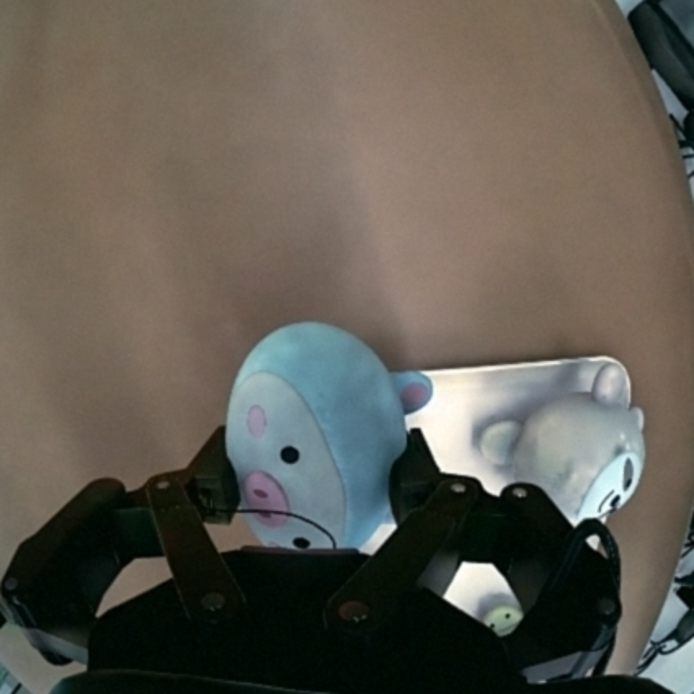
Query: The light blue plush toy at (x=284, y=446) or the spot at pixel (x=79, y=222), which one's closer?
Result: That would be the light blue plush toy at (x=284, y=446).
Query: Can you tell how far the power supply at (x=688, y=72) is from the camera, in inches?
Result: The depth is 6.8 inches.
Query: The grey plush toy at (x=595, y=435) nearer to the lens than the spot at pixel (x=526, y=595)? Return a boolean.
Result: false
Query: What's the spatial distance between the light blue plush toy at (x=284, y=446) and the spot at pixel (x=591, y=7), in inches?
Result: 16.1 inches
